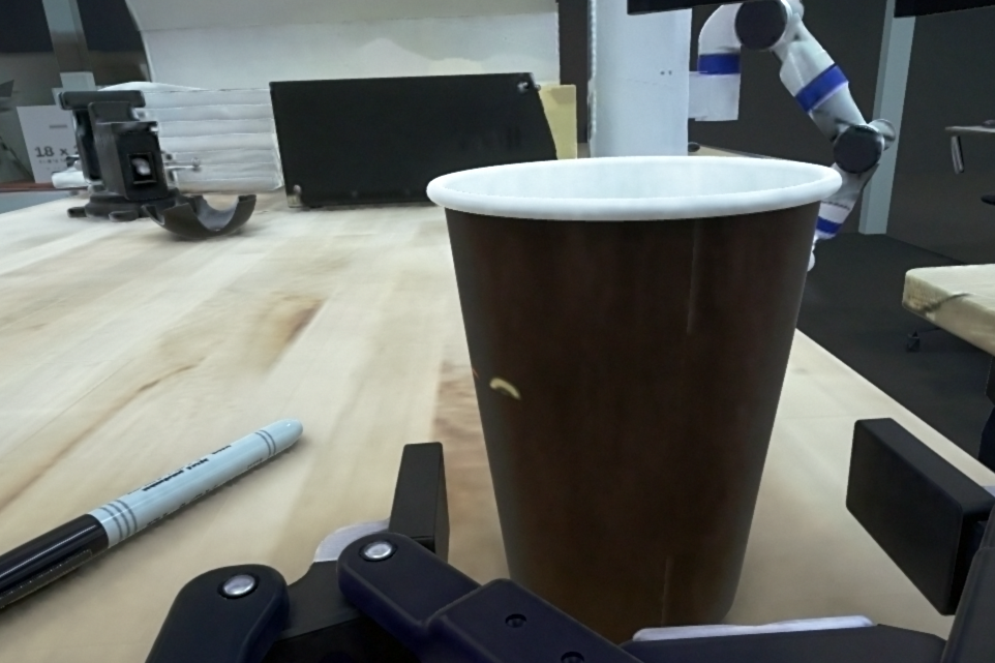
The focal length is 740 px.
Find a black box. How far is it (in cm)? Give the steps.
Position in the image: (389, 147)
Edges: (278, 146), (550, 129)
Apparent size = √((550 − 278)² + (146 − 129)²) = 273 px
Physical size ≈ 32.7 cm
Distance = focal length × physical size / apparent size = 740 × 32.7 / 273 = 88.6 cm
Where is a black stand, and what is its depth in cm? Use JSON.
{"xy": [109, 131], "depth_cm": 86.9}
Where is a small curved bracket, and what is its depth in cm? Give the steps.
Position in the image: (183, 214)
Edges: (150, 217), (251, 215)
Apparent size = √((251 − 150)² + (217 − 215)²) = 101 px
Physical size ≈ 10.0 cm
Distance = focal length × physical size / apparent size = 740 × 10.0 / 101 = 73.3 cm
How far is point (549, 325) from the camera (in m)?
0.142
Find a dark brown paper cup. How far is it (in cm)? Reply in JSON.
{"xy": [698, 296], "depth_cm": 13.6}
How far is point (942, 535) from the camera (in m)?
0.124
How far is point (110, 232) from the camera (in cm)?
81.4
